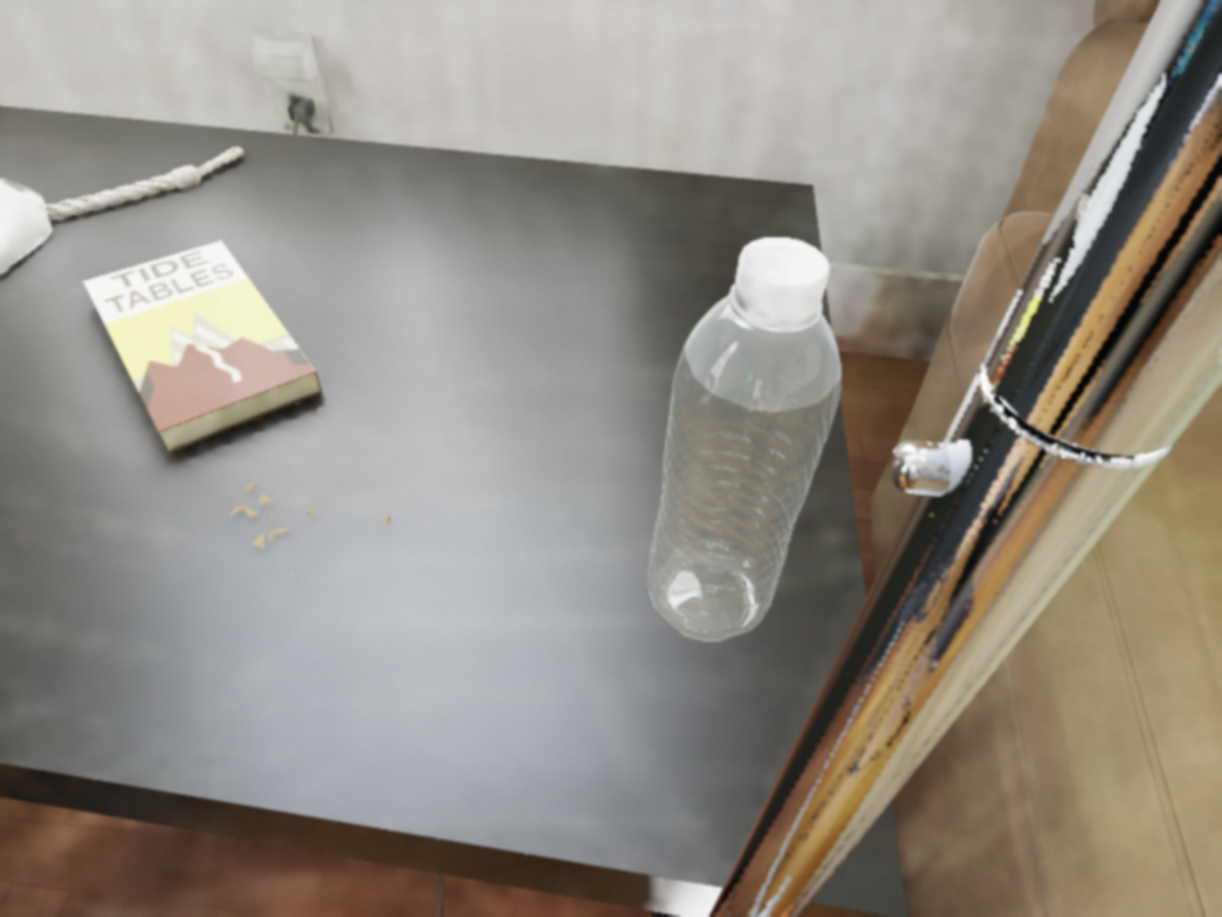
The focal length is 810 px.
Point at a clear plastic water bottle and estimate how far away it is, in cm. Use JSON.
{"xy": [743, 483], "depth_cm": 30.2}
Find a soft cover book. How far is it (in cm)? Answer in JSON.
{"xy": [185, 357], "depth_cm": 48.8}
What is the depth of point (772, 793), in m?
0.216
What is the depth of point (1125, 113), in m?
0.081
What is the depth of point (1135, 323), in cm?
8.7
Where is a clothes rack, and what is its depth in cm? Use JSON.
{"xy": [980, 534], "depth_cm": 11.5}
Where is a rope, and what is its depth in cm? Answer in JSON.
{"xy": [175, 175], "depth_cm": 65.0}
